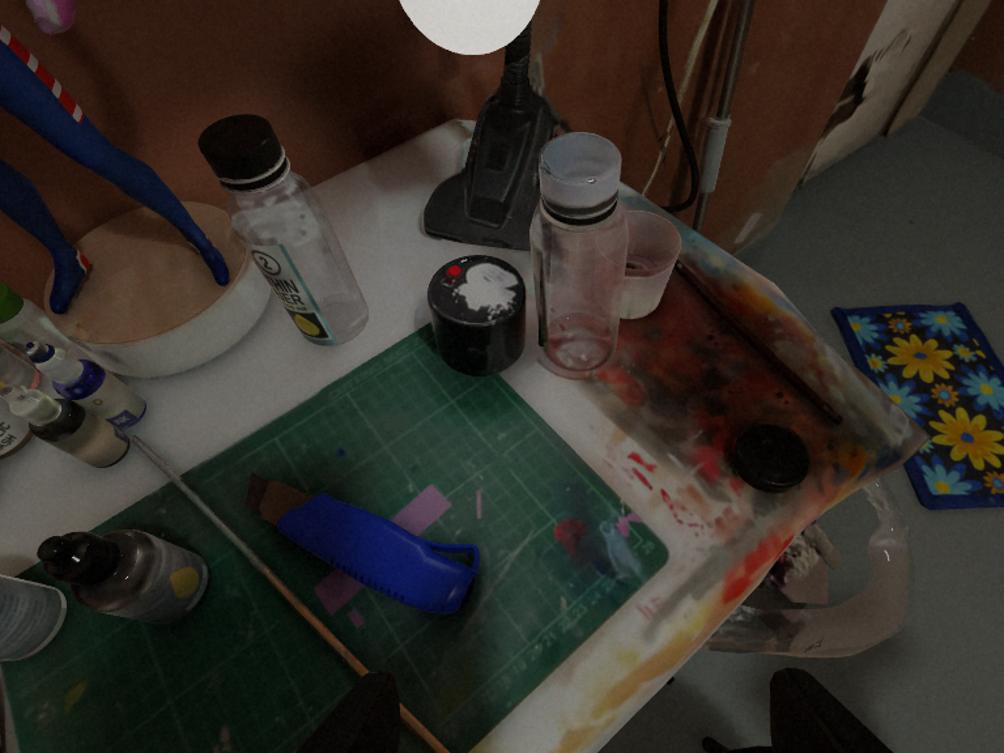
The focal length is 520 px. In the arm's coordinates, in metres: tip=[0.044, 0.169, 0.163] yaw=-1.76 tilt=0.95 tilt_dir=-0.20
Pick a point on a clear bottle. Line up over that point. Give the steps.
Clear bottle: at (590, 269)
Where the gripper would land: (557, 699)
Gap right in the image ≈ 0.018 m
Gap up in the image ≈ 0.186 m
Image right, in the arm's axes = (cos(yaw), sin(yaw)) = (cos(-1.76), sin(-1.76)) = (-0.188, -0.982)
Image up, in the arm's axes = (-sin(yaw), cos(yaw)) = (0.982, -0.188)
Move = gap right × image right + gap up × image up = 0.018 × (-0.188, -0.982) + 0.186 × (0.982, -0.188) = (0.179, -0.053) m
New position = tip + move = (0.044, 0.169) + (0.179, -0.053) = (0.223, 0.116) m
Distance to move = √(0.179² + (-0.053)²) = 0.187 m
Already lined up (within 0.02 m)? 0.187 ≥ 0.02, so no
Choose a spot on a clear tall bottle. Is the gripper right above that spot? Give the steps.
Clear tall bottle: at (277, 241)
Where the gripper would land: (557, 699)
Gap right in the image ≈ -0.148 m
Gap up in the image ≈ 0.207 m
Image right, in the arm's axes = (cos(yaw), sin(yaw)) = (cos(-1.76), sin(-1.76)) = (-0.188, -0.982)
Image up, in the arm's axes = (-sin(yaw), cos(yaw)) = (0.982, -0.188)
Move = gap right × image right + gap up × image up = -0.148 × (-0.188, -0.982) + 0.207 × (0.982, -0.188) = (0.231, 0.106) m
New position = tip + move = (0.044, 0.169) + (0.231, 0.106) = (0.275, 0.275) m
Distance to move = √(0.231² + 0.106²) = 0.254 m
Lined up (within 0.02 m)? 0.254 ≥ 0.02, so no
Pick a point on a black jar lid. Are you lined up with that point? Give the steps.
Black jar lid: at (761, 463)
Where the gripper would land: (557, 699)
Gap right in the image ≈ 0.118 m
Gap up in the image ≈ 0.115 m
Image right, in the arm's axes = (cos(yaw), sin(yaw)) = (cos(-1.76), sin(-1.76)) = (-0.188, -0.982)
Image up, in the arm's axes = (-sin(yaw), cos(yaw)) = (0.982, -0.188)
Move = gap right × image right + gap up × image up = 0.118 × (-0.188, -0.982) + 0.115 × (0.982, -0.188) = (0.091, -0.137) m
New position = tip + move = (0.044, 0.169) + (0.091, -0.137) = (0.135, 0.032) m
Distance to move = √(0.091² + (-0.137)²) = 0.164 m
Lined up (within 0.02 m)? 0.164 ≥ 0.02, so no
